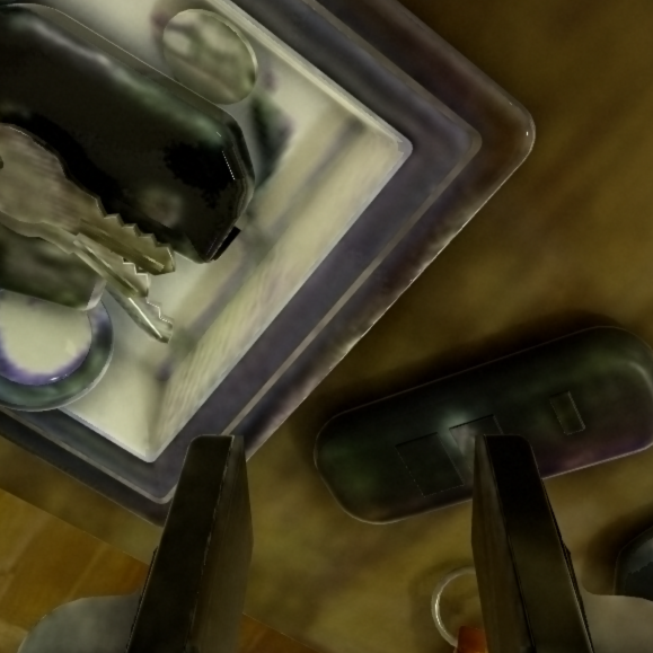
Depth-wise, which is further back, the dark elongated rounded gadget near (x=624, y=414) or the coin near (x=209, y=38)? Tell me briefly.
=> The dark elongated rounded gadget is the more distant one.
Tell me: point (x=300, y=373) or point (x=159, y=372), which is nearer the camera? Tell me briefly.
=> Going with point (x=300, y=373).
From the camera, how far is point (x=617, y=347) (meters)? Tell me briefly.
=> The depth is 0.173 m.
